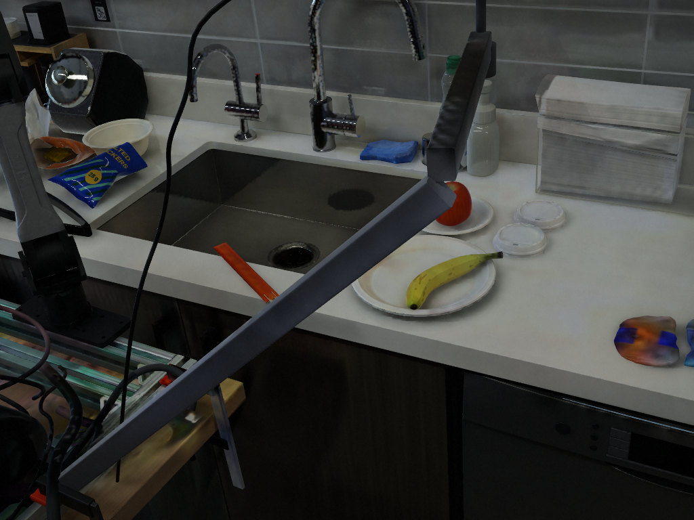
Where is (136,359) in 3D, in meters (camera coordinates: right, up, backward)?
(-0.305, -0.145, -1.196)

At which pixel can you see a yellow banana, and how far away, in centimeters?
(413,296), 122.8 centimeters

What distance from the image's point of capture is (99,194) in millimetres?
1648

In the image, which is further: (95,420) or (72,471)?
(95,420)

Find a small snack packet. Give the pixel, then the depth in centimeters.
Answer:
(642, 345), 112.2 centimeters

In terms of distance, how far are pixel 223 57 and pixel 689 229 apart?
106.5 centimetres

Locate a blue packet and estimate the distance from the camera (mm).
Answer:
(93, 179), 1656 mm

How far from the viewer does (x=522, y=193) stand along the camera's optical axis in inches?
60.35

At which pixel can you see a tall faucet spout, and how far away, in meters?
[318, 55], 1.665 meters

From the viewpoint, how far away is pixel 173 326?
1477 millimetres

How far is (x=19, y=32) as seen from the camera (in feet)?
6.69

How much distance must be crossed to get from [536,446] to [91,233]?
883 mm

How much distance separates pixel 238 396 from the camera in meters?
1.19

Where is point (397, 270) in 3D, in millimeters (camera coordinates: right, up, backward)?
(82, -17, -1342)

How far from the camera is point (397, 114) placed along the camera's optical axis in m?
1.71

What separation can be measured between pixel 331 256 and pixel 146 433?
0.33m

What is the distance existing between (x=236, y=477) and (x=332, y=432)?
275mm

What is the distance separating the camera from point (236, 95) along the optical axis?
1810mm

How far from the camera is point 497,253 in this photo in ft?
4.26

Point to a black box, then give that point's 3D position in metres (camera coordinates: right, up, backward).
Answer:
(50, 16), at (-0.693, 0.570, -1.928)

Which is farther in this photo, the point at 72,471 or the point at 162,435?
the point at 162,435
